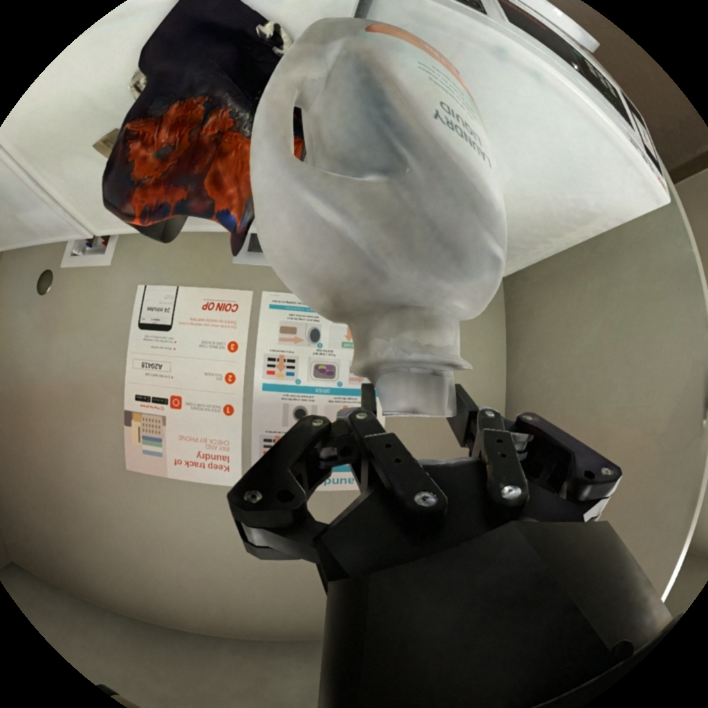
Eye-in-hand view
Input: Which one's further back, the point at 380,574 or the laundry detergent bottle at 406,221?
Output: laundry detergent bottle at 406,221
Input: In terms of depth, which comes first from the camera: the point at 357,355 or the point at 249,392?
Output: point at 357,355
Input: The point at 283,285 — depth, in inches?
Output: 33.8
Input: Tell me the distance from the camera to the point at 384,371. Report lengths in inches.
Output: 5.9
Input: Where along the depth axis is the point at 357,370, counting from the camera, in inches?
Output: 6.1
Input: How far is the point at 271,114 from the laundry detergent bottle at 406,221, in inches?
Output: 3.7
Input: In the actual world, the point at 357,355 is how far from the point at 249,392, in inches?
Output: 28.8
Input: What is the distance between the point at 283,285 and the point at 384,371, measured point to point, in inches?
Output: 30.7
